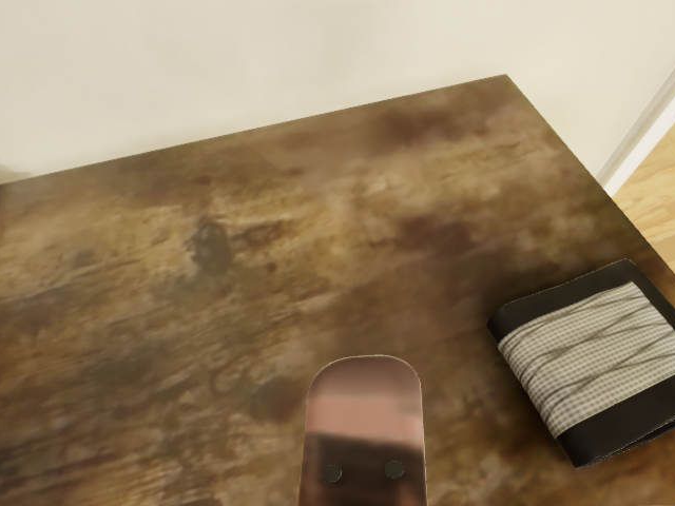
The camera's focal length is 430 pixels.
**Question:** How far back from the lens is the black wallet located at (x=602, y=386)? Answer in centimetres.
**Answer:** 22.0 cm

**Question:** How far does pixel (x=618, y=373) lie from the point of view of this shot? Answer in centimetres.
**Answer:** 22.3 cm

**Question:** Which object lies further away from the lens, pixel (x=42, y=376) or pixel (x=74, y=59)?
**Answer:** pixel (x=74, y=59)

**Question:** Where along the depth axis is pixel (x=194, y=239), counting from the camera? Answer in centimetres.
**Answer:** 30.5 cm

**Question:** Which is closest to the camera between pixel (x=338, y=374) and pixel (x=405, y=183)?
**Answer:** pixel (x=338, y=374)

**Question:** is pixel (x=304, y=90) further away than 50 cm from cam
(yes/no)
**Answer:** no

**Question:** Give me the direct distance from pixel (x=405, y=183) to the black wallet located at (x=602, y=386). Answer in centimetres.
**Answer:** 18.7 cm

